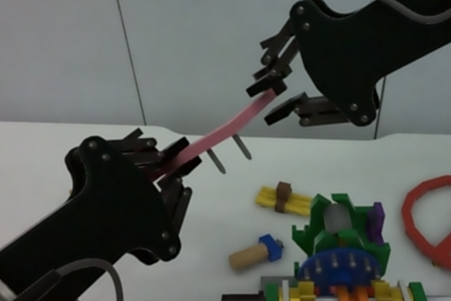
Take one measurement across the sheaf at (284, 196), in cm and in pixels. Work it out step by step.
Physical size: about 4.0 cm
Opposite edges: (280, 212), (288, 183)
Size in pixels = sqrt((288 - 280)^2 + (212 - 183)^2) = 30 px
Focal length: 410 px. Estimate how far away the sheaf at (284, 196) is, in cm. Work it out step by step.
Distance from the camera = focal length * physical size / size in pixels = 410 * 4.0 / 30 = 54.7 cm
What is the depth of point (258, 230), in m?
0.521
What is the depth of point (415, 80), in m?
0.636
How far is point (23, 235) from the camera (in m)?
0.204
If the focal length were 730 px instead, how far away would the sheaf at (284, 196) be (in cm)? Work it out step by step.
Distance from the camera = focal length * physical size / size in pixels = 730 * 4.0 / 30 = 97.3 cm
